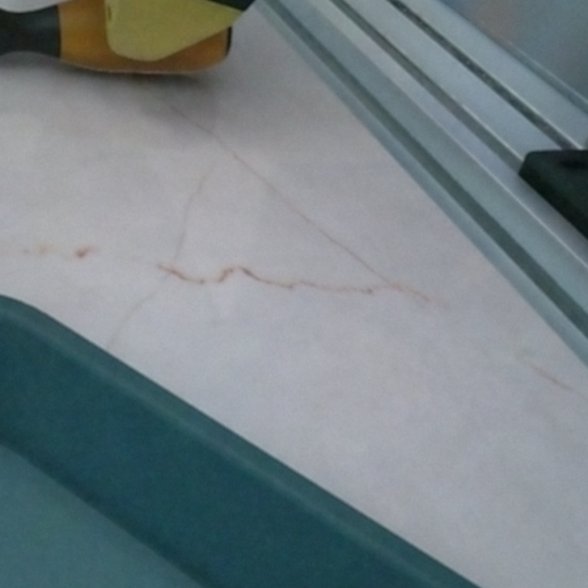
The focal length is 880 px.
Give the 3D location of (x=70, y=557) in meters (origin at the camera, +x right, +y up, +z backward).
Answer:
(-0.037, -0.044, -0.141)

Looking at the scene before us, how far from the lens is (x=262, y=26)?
36.6cm

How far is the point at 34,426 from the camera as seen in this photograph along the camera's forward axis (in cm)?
15.1

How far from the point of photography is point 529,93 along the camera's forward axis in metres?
0.37

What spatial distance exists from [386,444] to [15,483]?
0.257 feet

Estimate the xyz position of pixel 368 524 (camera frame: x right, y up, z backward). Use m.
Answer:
(0.011, -0.033, -0.125)

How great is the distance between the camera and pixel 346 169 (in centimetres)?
28.5

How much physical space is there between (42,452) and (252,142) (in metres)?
0.15

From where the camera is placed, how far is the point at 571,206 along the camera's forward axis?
0.949ft

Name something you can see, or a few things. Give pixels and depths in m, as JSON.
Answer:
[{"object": "screwdriver", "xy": [70, 43], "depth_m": 0.286}]

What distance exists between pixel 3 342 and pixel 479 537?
3.83 inches

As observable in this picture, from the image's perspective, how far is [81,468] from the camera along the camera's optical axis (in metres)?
0.15

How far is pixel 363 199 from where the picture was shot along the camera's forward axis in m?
0.27

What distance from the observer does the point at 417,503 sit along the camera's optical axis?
0.576 ft

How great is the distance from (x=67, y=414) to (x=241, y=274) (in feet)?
0.29
